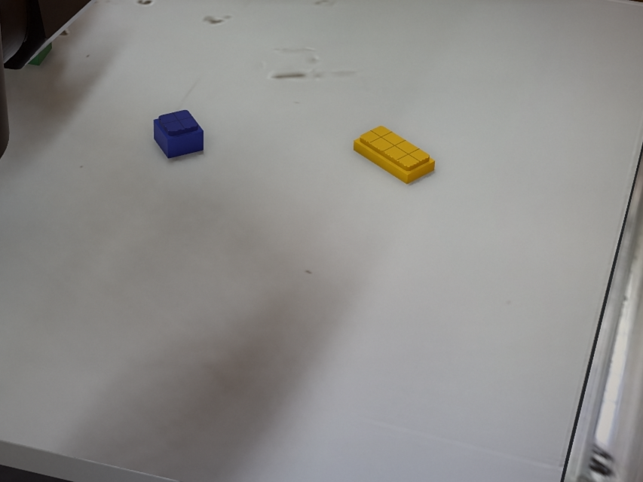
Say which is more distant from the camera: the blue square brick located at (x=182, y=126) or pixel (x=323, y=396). The blue square brick located at (x=182, y=126) sits farther back.
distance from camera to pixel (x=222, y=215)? Roughly 137 centimeters from the viewpoint.
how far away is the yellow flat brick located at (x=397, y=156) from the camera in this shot Depth: 142 centimeters.
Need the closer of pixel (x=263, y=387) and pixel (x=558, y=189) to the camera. It's pixel (x=263, y=387).
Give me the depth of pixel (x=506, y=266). Around 133 centimeters.
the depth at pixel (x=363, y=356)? About 124 centimeters.
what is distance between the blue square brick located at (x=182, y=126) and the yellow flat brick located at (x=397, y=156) My estimate is 18 centimeters.
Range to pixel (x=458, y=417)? The depth is 120 centimeters.
